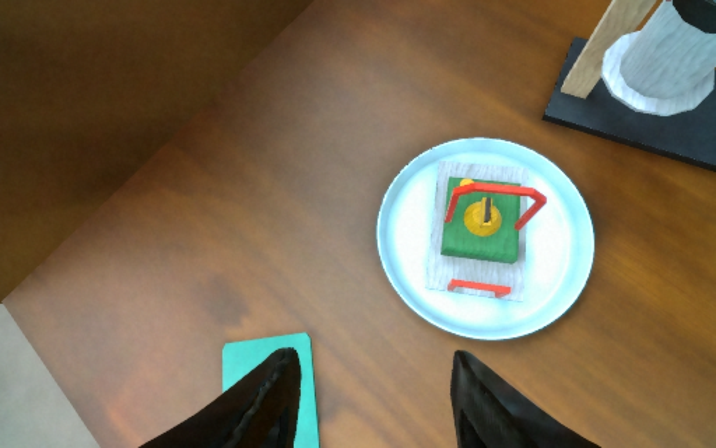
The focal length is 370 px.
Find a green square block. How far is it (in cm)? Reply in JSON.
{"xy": [491, 226], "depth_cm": 31.6}
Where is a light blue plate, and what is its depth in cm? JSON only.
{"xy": [546, 277], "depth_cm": 33.0}
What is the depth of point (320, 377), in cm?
33.4
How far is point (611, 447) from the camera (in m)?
0.290
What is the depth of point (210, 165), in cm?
41.5
